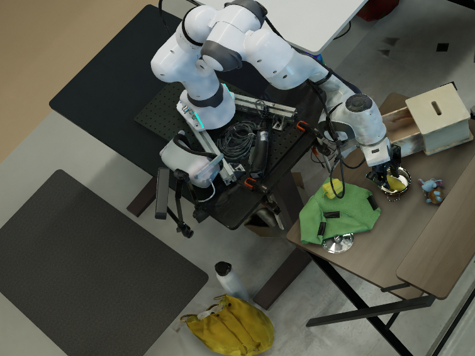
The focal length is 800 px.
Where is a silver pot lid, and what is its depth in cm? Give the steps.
Pixel: (336, 243)
Edges: (322, 246), (352, 242)
Size in pixels = √((352 − 322)² + (246 − 242)²) = 30 px
Real size ≈ 8.9 cm
Depth = focal length × real size / size in pixels = 800 × 8.9 / 30 = 237.3 cm
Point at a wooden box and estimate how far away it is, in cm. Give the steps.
Pixel: (446, 112)
Edges: (417, 95), (438, 151)
Size in pixels = √((438 − 417)² + (151 − 95)²) = 60 px
Real size ≈ 18.3 cm
Depth = focal length × real size / size in pixels = 800 × 18.3 / 60 = 244.0 cm
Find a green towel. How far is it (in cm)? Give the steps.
Pixel: (345, 217)
Edges: (299, 217), (372, 196)
Size in pixels = √((372 − 299)² + (217 − 196)²) = 76 px
Real size ≈ 23.2 cm
Depth = focal length × real size / size in pixels = 800 × 23.2 / 76 = 244.2 cm
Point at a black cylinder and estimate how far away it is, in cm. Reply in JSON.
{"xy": [262, 137], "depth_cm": 264.4}
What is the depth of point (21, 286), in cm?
363.0
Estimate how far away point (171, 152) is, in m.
2.638
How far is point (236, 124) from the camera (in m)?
2.758
